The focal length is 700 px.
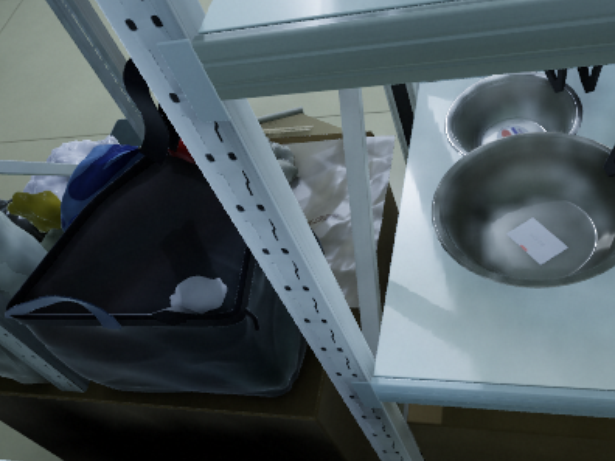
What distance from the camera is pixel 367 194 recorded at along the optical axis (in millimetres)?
835

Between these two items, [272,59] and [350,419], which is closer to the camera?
[272,59]

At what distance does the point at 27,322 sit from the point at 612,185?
2.183 ft

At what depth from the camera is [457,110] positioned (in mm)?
940

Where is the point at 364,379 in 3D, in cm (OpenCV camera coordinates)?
(6.3, 16.6, 78.2)

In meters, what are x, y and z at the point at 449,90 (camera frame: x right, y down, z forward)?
(0.209, -0.205, 1.032)

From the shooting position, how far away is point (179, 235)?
0.791 metres

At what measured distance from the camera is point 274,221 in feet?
1.854

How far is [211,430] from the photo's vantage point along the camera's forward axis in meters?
1.006

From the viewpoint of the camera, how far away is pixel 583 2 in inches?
13.83

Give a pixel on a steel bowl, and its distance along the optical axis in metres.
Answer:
(497, 210), 0.815 metres

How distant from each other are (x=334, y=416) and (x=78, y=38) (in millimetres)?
705

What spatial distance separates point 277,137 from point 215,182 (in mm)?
699

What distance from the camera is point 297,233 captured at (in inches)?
23.11

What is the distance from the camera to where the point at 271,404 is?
0.913 m

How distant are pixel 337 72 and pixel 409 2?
0.060 meters

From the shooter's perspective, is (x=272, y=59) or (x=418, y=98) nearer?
(x=272, y=59)

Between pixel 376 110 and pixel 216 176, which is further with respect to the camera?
pixel 376 110
